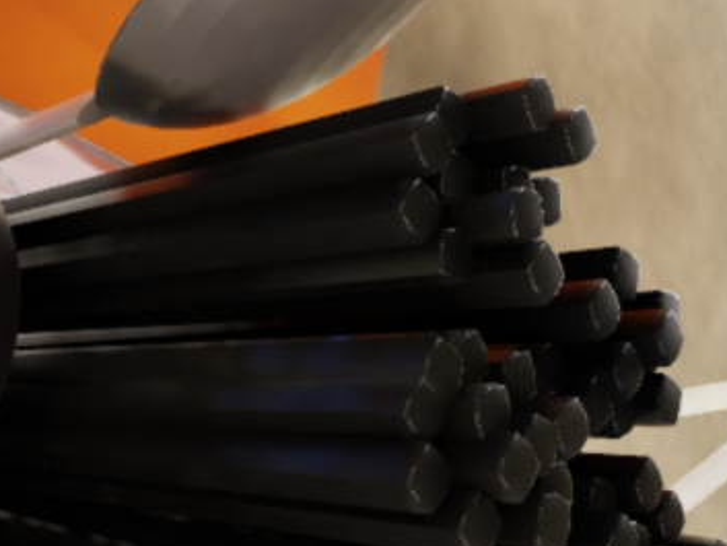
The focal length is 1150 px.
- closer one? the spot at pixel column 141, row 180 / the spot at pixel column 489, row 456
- the spot at pixel column 489, row 456
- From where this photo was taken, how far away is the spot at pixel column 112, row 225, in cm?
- 17.5 centimeters
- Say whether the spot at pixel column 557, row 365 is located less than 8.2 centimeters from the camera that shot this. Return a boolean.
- false
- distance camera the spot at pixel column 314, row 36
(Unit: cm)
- 15.2 centimeters
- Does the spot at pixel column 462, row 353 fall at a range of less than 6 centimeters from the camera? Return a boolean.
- false
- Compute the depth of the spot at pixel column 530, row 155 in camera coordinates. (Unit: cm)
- 14.3 centimeters
